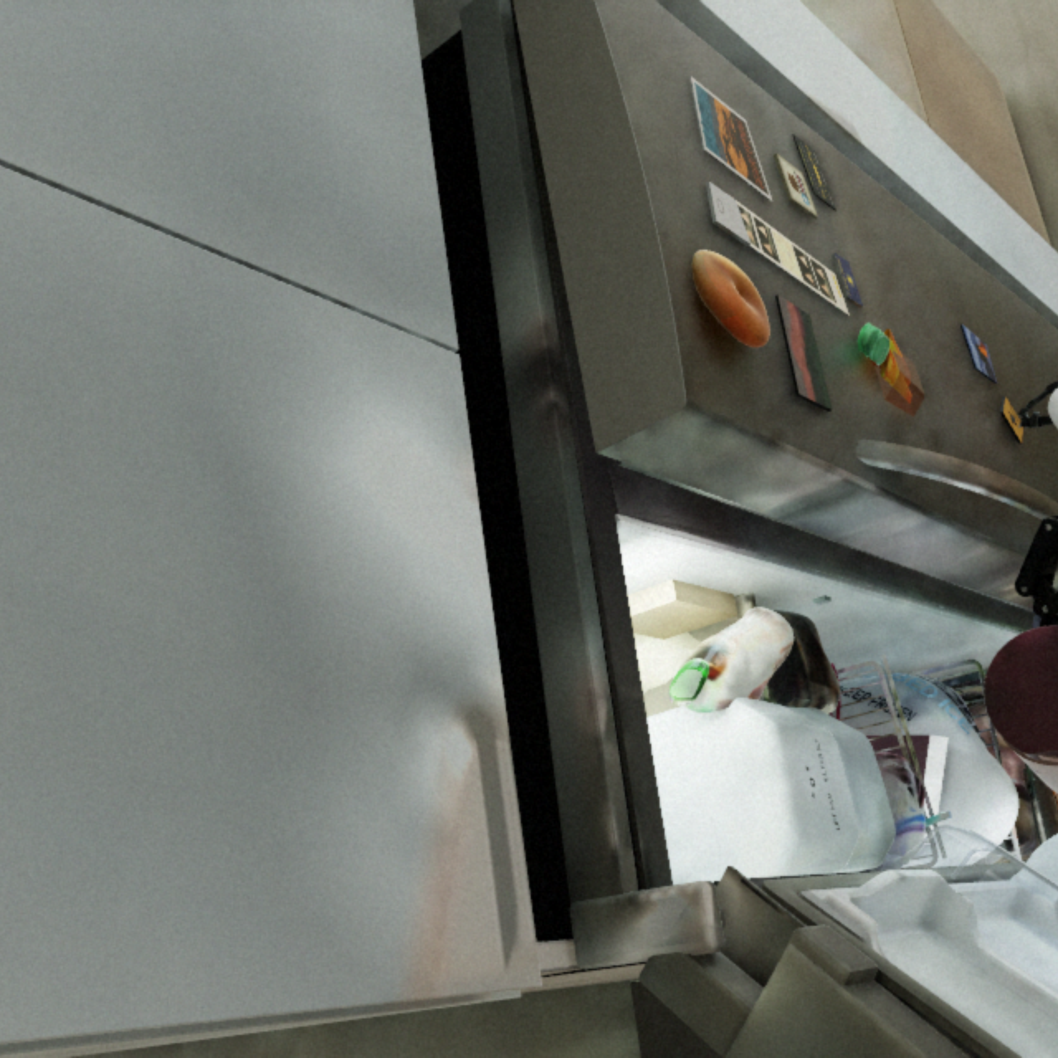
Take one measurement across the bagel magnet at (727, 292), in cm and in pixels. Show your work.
True size ≈ 9.6 cm
Edge pixels: (696, 253), (766, 341)
Apparent size = √((766 - 696)² + (341 - 253)²) = 112 px
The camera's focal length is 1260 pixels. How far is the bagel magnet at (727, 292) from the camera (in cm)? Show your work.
Distance from the camera = focal length · true size / apparent size = 1260 · 9.6 / 112 = 108.0 cm
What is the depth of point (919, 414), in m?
1.359
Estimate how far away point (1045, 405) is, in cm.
177.5
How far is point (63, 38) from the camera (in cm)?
82.5
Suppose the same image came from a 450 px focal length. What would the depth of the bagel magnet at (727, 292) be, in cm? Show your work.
Distance from the camera = focal length · true size / apparent size = 450 · 9.6 / 112 = 38.6 cm
